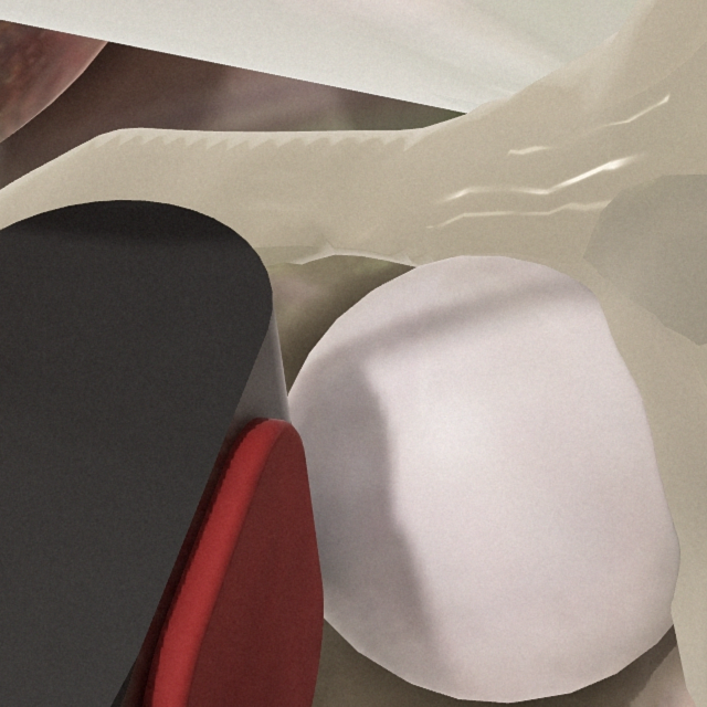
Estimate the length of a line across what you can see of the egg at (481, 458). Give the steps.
Real size: about 4.2 cm
Endpoints: (447, 258), (522, 701)
Size in the image = sqrt((522 - 447)^2 + (701 - 258)^2) = 449 px
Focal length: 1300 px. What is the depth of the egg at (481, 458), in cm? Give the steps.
Depth = focal length * real size / size in the image = 1300 * 4.2 / 449 = 12.2 cm
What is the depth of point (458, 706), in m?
0.147
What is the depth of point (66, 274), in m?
0.094
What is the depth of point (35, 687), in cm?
7.1
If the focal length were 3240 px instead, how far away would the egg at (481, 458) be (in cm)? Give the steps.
Depth = focal length * real size / size in the image = 3240 * 4.2 / 449 = 30.3 cm
